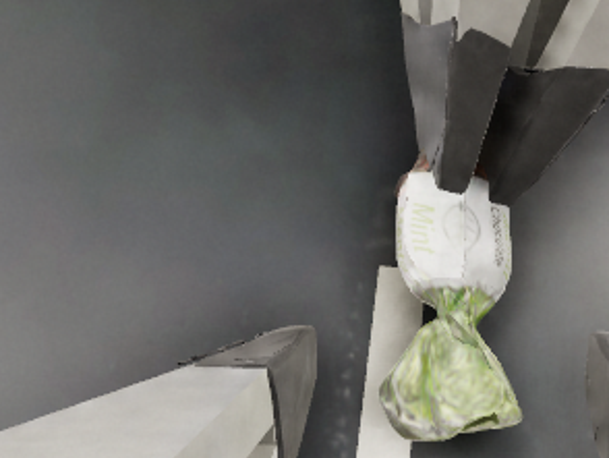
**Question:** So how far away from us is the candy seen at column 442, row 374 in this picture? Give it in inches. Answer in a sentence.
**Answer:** It's 6.5 inches away.

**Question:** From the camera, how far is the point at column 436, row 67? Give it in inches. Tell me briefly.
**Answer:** Estimated at 6.4 inches.

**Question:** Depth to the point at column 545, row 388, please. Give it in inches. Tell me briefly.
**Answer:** About 6.9 inches from the camera.

